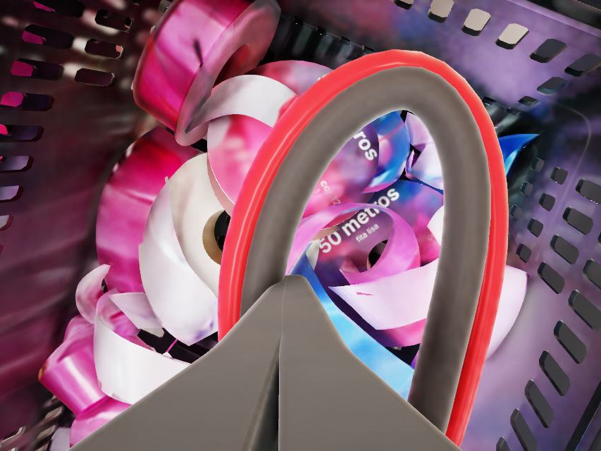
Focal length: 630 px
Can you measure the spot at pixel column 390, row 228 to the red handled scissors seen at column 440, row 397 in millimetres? 297
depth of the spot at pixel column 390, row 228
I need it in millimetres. 388
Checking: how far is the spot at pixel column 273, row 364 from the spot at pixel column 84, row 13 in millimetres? 268
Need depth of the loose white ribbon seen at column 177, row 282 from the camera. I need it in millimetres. 385
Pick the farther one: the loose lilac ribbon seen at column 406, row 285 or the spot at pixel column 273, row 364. loose lilac ribbon seen at column 406, row 285
